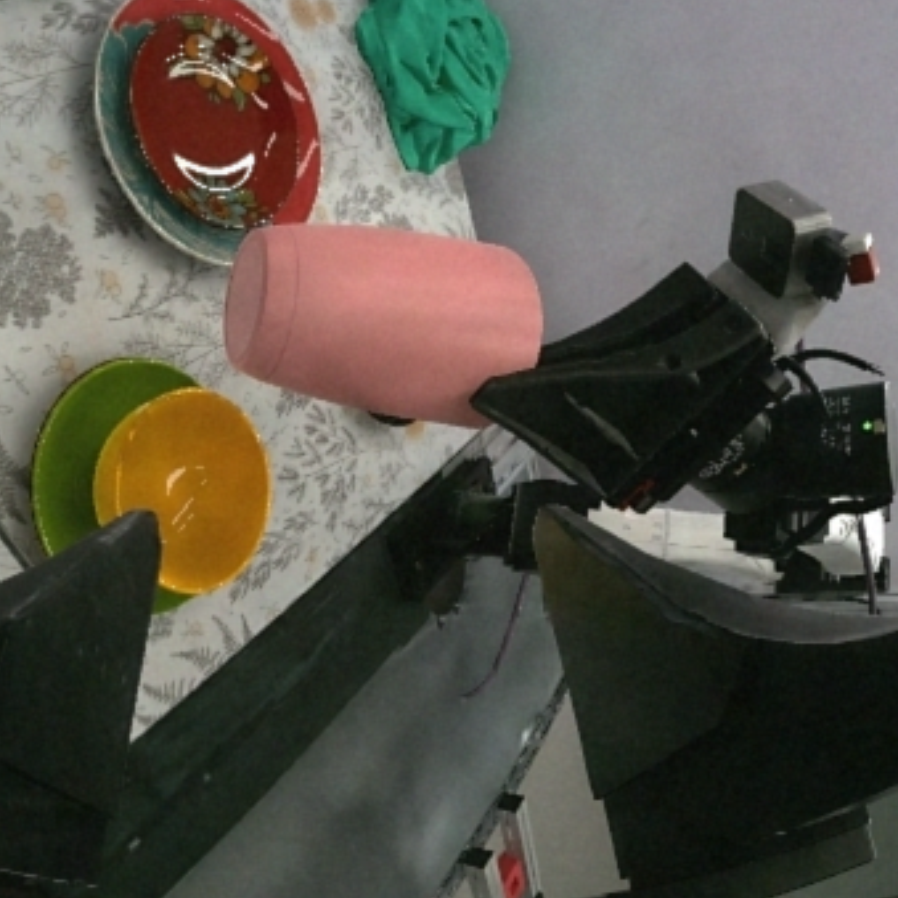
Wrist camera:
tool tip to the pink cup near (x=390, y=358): 10.4 centimetres
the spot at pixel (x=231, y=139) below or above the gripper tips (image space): Above
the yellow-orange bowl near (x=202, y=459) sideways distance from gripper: 9.0 centimetres left
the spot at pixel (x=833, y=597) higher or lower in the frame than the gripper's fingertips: Lower
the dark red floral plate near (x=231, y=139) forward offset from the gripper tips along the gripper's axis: 37.4 centimetres
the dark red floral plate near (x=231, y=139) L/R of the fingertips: Left
